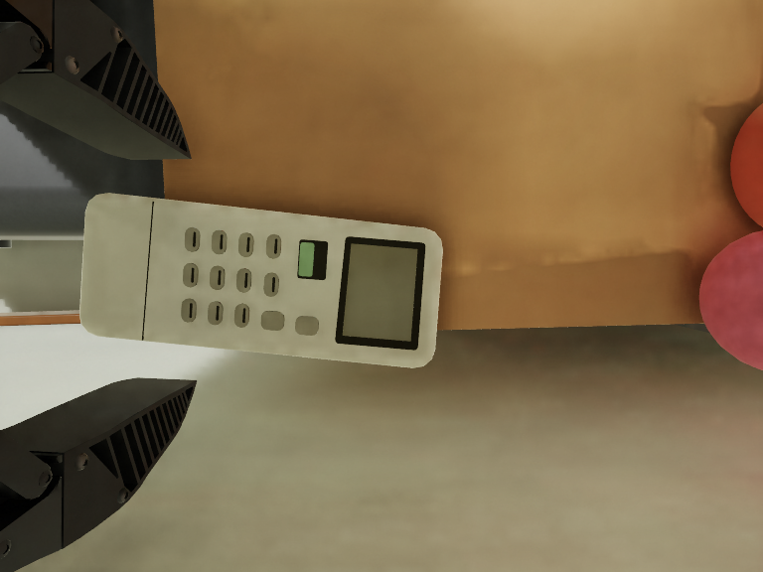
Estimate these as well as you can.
* **gripper lateral delta to the point at <45, 142>:** 27.7 centimeters left
* **pre-approach TCP alignment for the point at <32, 183>:** 29.2 centimeters left, 9.3 centimeters up
* **the point at <32, 183> offset from the fingertips along pointing direction:** 24.8 centimeters
* **Gripper-view vertical move to the point at <142, 183>:** up
* **wrist-cam vertical offset from the gripper axis to the point at <45, 142>:** 13.3 centimeters up
* **required lateral move for the point at <142, 183>:** left
